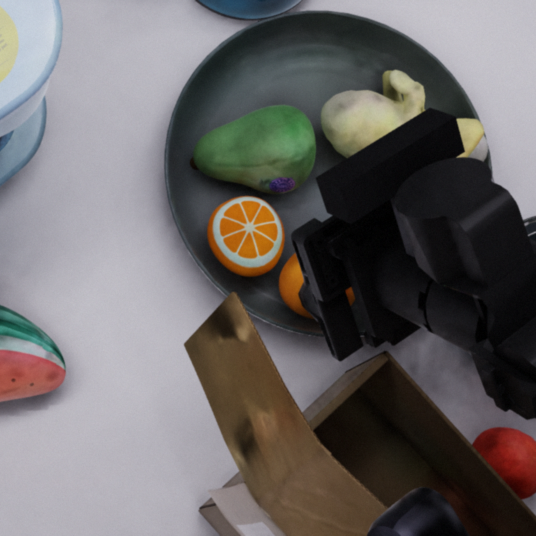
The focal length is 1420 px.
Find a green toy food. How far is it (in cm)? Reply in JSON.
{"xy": [237, 148], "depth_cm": 101.2}
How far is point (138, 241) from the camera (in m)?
1.037
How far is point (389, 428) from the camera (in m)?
1.043
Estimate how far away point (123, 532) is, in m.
0.994
